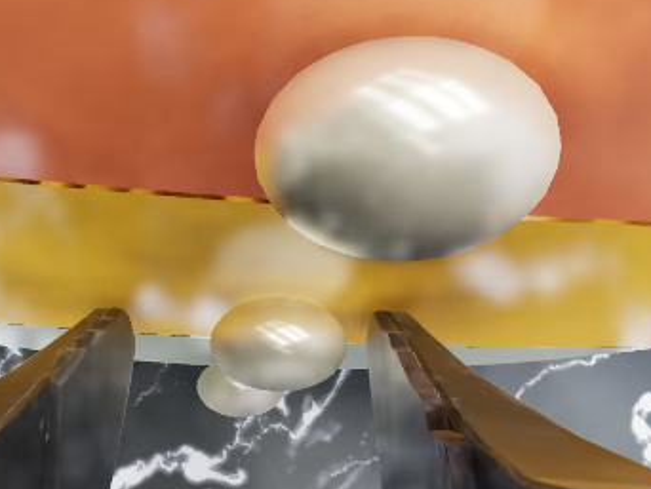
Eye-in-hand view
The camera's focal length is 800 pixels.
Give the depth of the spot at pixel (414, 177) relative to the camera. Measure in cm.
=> 5.4 cm
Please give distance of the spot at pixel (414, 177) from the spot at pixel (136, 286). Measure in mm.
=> 84 mm
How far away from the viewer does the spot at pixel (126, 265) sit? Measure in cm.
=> 11.7 cm
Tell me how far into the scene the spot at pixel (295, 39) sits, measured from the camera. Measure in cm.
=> 6.1 cm
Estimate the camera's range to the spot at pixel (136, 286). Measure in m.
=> 0.128 m
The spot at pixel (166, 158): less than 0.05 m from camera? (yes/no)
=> no
